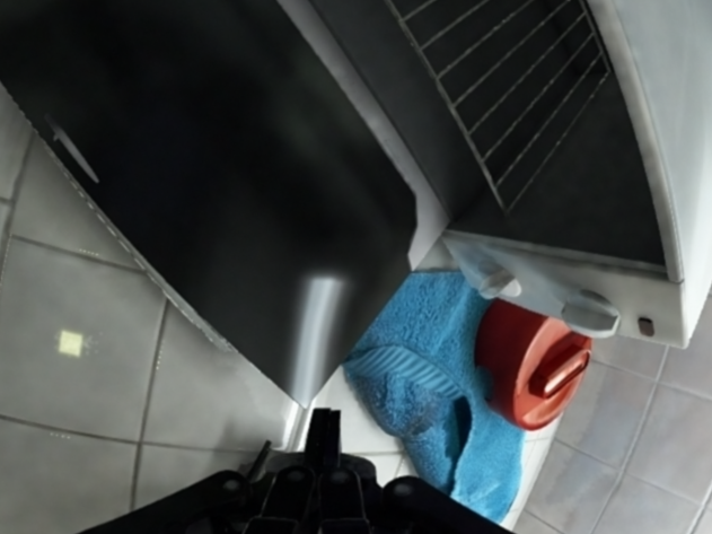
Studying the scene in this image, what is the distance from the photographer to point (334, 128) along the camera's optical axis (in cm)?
24.8

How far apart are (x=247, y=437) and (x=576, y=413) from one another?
40.6 cm

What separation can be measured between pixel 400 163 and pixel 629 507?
1.515ft

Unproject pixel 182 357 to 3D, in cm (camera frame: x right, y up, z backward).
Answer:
(-10.7, -5.6, -25.5)

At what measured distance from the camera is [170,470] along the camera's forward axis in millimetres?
261

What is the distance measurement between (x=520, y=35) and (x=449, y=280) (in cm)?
21.1

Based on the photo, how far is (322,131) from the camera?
0.243 meters

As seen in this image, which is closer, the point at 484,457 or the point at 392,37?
the point at 392,37

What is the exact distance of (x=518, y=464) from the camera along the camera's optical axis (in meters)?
0.441

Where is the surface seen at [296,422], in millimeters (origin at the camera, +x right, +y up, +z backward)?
(-43, -113, -305)

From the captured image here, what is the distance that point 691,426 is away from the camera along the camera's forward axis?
1.182ft

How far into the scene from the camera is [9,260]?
192 mm

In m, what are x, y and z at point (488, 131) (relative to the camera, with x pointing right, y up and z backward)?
(0.097, 0.099, -0.305)

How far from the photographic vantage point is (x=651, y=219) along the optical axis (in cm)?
19.3

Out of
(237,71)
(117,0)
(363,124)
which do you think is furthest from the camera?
(363,124)

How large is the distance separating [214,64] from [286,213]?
0.088 meters

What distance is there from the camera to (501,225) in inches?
10.63

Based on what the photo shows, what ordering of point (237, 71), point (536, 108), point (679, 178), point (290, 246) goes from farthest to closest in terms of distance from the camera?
point (536, 108)
point (290, 246)
point (237, 71)
point (679, 178)

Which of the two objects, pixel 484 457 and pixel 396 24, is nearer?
pixel 396 24

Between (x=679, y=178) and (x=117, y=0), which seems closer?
(x=679, y=178)

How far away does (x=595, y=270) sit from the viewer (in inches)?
8.10

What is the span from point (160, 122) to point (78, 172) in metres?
0.046

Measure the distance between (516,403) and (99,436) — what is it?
12.13 inches
